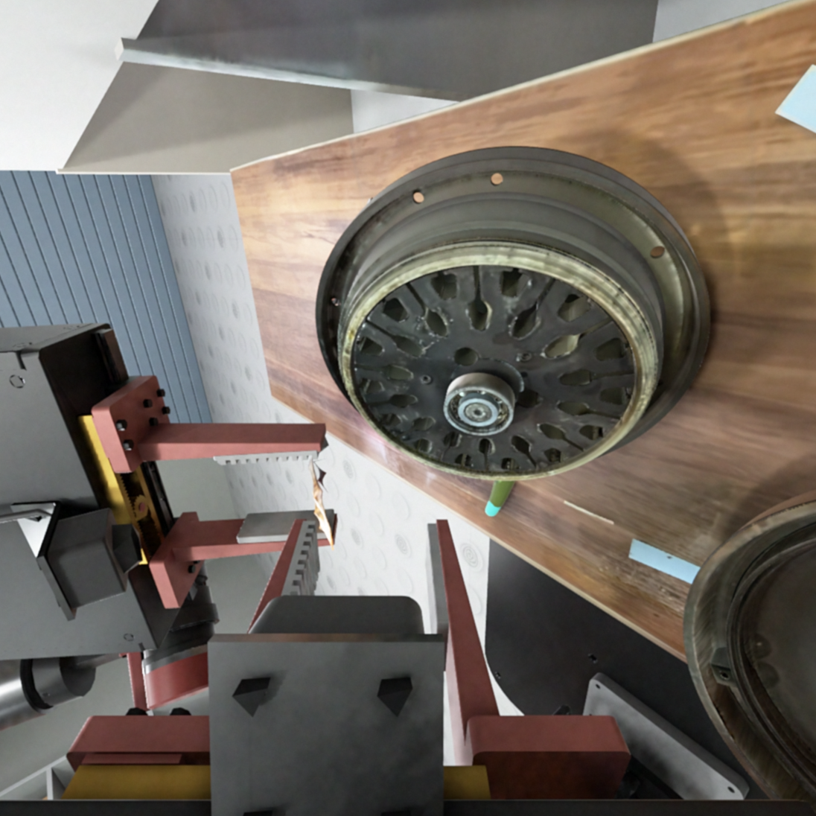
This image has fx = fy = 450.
Give me the width of the fan motor, please. Give it in metres. Format: JSON

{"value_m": 0.18}

ok so the long light-blue strip and the fan motor, which one is further away from the camera in this shot
Format: JSON

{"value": "long light-blue strip"}

what is distance between the long light-blue strip at pixel (x=682, y=566) and the fan motor at pixel (x=470, y=368)
Give it in metres. Format: JSON

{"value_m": 0.19}

